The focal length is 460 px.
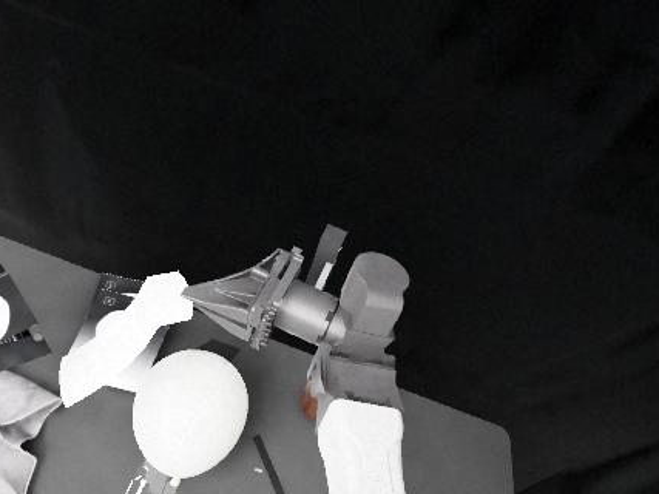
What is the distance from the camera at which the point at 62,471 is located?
636mm

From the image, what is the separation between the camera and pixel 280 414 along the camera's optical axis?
31.24 inches

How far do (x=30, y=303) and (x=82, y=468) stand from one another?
315 millimetres

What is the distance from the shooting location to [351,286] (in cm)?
44.4

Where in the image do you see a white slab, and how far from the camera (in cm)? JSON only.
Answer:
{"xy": [142, 311], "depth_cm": 48.0}

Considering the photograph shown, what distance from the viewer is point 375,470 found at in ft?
1.15

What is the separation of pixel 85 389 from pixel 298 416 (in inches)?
15.79

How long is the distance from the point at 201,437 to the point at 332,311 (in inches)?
11.02

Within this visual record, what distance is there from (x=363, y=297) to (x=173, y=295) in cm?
20.1

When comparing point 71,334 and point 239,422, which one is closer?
point 239,422

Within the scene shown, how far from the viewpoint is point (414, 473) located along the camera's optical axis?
79.8cm

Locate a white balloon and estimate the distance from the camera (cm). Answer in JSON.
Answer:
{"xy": [206, 391], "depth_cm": 61.3}

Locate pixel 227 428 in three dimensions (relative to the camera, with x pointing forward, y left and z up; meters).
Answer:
(0.623, 0.141, -0.250)

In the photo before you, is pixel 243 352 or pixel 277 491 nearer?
pixel 277 491

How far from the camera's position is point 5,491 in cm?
59.0

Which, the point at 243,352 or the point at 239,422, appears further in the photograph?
the point at 243,352

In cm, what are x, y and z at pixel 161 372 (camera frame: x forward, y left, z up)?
(62.7, 23.5, -17.6)

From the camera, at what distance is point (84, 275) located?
857 mm

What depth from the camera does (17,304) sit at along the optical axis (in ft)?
1.50
